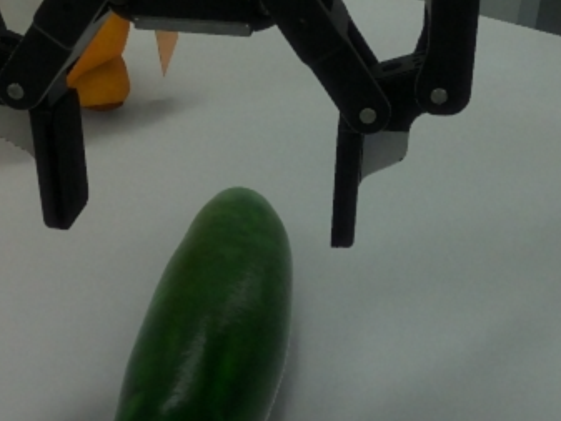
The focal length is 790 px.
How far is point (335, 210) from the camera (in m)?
0.223
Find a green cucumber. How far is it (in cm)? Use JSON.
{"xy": [203, 411], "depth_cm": 21.5}
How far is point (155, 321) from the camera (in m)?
0.243
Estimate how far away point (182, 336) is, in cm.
23.3
